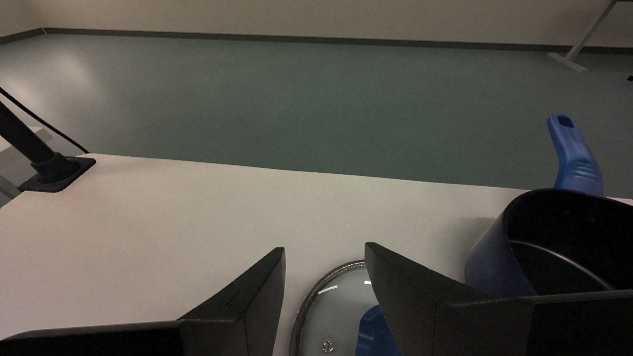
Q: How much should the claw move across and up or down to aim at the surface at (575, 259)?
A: 29.5 centimetres to the right, 8.2 centimetres down
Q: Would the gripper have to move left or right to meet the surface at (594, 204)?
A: right
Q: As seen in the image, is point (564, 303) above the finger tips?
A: no
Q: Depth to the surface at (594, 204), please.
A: 21.7 centimetres
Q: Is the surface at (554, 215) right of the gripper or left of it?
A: right
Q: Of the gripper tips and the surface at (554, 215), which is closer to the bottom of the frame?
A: the gripper tips
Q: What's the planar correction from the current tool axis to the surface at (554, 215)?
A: 25.7 centimetres to the right, 2.8 centimetres down
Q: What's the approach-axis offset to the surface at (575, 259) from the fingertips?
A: 11.7 centimetres
